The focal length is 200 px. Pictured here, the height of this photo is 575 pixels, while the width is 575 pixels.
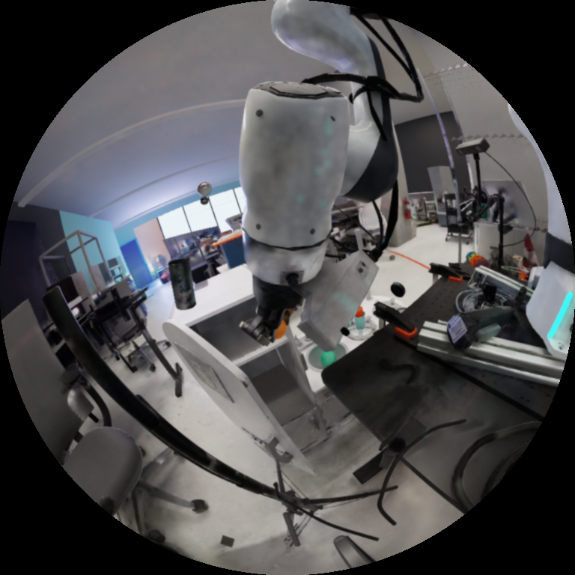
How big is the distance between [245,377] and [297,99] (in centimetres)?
23.0

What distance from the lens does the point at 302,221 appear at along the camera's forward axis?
0.15m

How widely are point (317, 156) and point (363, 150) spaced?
10.2 cm

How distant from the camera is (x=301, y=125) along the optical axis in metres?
0.09

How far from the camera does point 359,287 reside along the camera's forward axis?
0.20 m

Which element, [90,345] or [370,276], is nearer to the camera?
[90,345]

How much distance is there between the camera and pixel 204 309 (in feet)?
1.30

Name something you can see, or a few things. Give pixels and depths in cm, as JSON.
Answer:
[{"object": "grey chair", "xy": [129, 445], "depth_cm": 38.1}, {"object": "fridge door", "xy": [217, 379], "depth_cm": 22.5}]

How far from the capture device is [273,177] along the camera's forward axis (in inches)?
4.56

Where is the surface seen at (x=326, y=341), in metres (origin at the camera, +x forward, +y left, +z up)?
(0.166, -0.034, -0.047)

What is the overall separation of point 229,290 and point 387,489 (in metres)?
0.89

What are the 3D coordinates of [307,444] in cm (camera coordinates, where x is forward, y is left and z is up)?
(65.4, -8.4, -66.3)

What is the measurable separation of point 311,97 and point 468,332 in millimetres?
288

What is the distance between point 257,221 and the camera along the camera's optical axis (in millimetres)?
152

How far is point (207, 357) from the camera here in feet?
0.68

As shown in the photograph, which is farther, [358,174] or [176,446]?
[358,174]

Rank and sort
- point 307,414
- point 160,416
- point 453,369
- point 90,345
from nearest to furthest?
point 90,345, point 160,416, point 453,369, point 307,414

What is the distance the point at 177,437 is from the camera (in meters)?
0.12
